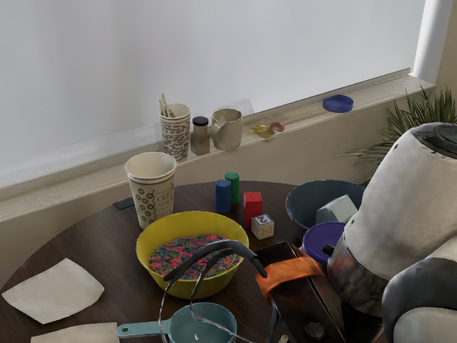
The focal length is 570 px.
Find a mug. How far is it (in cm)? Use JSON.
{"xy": [226, 140], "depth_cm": 163.6}
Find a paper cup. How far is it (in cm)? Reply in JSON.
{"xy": [149, 166], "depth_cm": 103.5}
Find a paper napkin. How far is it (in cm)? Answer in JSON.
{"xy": [48, 295], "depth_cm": 88.5}
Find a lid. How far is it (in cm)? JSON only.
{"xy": [333, 106], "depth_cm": 188.1}
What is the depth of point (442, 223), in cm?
44.6
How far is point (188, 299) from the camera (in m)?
0.875
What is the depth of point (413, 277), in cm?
38.5
